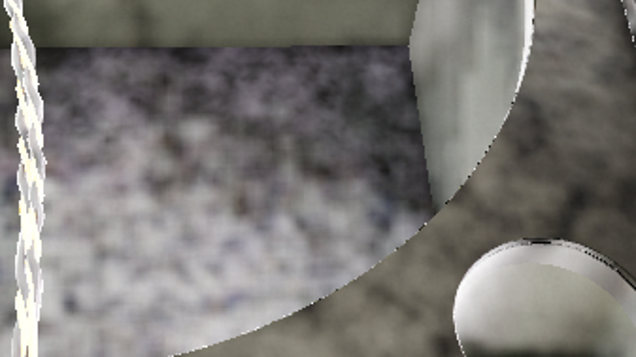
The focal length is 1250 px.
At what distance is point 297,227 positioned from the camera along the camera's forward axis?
893mm

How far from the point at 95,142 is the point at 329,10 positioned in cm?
20.5

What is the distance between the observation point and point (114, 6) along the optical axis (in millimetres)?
937

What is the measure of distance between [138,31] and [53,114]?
0.09 m

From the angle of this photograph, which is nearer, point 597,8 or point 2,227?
point 597,8

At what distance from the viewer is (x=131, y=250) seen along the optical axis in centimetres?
87.0

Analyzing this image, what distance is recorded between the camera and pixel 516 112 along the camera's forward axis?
0.50 metres

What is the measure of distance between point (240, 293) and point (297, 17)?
0.23 m

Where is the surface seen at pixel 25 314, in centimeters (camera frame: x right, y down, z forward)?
(-9.3, 4.3, 39.1)

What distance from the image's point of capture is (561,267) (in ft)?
1.59

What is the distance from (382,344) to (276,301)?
42.4 cm

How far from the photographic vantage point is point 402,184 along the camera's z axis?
36.38 inches

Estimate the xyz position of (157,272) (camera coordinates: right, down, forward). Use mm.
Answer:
(-111, 65, 861)

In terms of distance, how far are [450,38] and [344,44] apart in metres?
0.15

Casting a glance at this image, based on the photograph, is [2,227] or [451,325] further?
[2,227]

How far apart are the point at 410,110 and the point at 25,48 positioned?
56.1 centimetres

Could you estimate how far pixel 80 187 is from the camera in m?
0.90

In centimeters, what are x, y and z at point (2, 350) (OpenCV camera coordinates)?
(-20.9, 11.4, 81.6)

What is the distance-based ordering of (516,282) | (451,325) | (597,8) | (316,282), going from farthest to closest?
(316,282)
(597,8)
(516,282)
(451,325)

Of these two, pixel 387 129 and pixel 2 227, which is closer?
pixel 2 227

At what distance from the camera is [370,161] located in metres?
0.93

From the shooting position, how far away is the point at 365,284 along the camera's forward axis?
451 mm

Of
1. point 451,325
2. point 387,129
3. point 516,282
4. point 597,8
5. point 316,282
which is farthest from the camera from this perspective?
point 387,129
